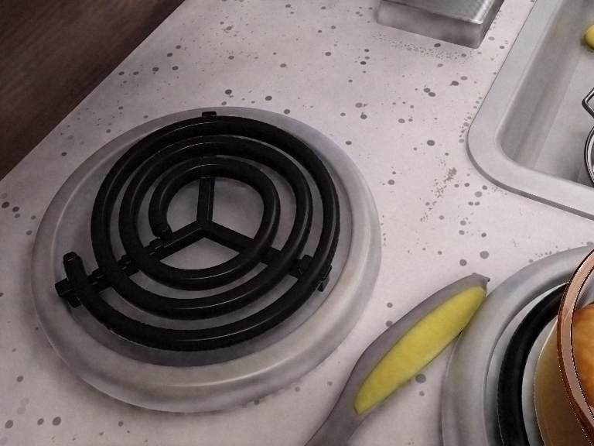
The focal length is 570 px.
Camera-to-surface at (377, 54) range?
=> roughly 28 cm
Compute the depth of the surface at (218, 282) in camera coordinates.
=> roughly 20 cm
Is the surface at (112, 97) nearer to the camera than the surface at (455, 272), or the other way round?
=> the surface at (455, 272)
In this picture, how far from the camera is the surface at (61, 161)?
=> roughly 26 cm
how far apart the surface at (61, 161) and the surface at (291, 152)
=> roughly 11 cm
What depth would a depth sensor at the camera report for the surface at (291, 152)?
=> roughly 23 cm
How much distance separates the camera from the surface at (387, 398)?
=> roughly 18 cm
